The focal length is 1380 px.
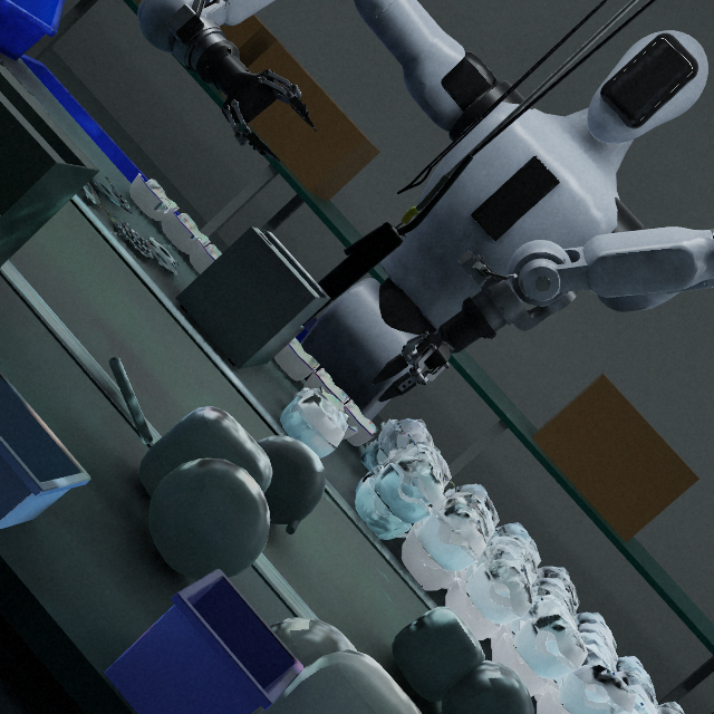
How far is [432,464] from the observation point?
1860mm

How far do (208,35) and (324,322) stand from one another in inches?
21.53

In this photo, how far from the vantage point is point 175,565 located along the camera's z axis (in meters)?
1.088

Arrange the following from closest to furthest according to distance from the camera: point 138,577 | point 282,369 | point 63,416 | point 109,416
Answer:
point 138,577, point 63,416, point 109,416, point 282,369

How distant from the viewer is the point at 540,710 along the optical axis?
1.757 metres

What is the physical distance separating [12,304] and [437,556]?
2.360 ft

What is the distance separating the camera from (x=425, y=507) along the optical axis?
1837 mm

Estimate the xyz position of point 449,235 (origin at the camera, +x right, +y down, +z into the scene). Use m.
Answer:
(0.149, -0.196, 2.228)

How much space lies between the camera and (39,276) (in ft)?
4.701

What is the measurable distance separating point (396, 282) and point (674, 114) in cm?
53.0

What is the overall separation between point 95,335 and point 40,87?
3.117 feet

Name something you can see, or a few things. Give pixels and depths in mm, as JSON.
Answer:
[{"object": "grey metallic machine", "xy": [258, 271], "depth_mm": 1843}, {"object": "white rounded housing", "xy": [330, 421], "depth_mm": 1788}]

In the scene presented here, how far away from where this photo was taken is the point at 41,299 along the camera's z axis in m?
1.362

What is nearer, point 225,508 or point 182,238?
point 225,508

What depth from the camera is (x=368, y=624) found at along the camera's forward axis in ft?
4.805

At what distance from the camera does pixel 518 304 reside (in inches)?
78.24

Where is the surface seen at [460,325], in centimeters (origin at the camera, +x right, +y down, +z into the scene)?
(15.0, -4.6, 200.4)

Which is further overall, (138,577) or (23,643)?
(23,643)
